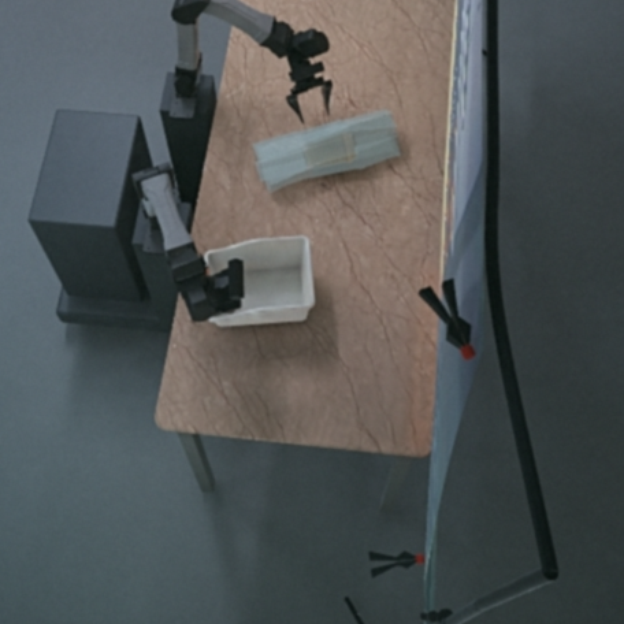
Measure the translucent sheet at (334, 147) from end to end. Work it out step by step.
Real size ≈ 39.8 cm
Opposite edges: (257, 168), (396, 132)
Apparent size = √((396 - 257)² + (168 - 132)²) = 144 px
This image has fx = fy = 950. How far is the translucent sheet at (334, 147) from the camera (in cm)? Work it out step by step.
Distance from the camera = focal length × real size / apparent size = 950 × 39.8 / 144 = 262.6 cm
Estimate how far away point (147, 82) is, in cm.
374.0
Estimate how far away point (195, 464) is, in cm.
273.2
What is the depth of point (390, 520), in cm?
297.9
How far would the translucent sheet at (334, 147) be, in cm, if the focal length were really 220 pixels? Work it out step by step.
Distance from the camera = focal length × real size / apparent size = 220 × 39.8 / 144 = 60.8 cm
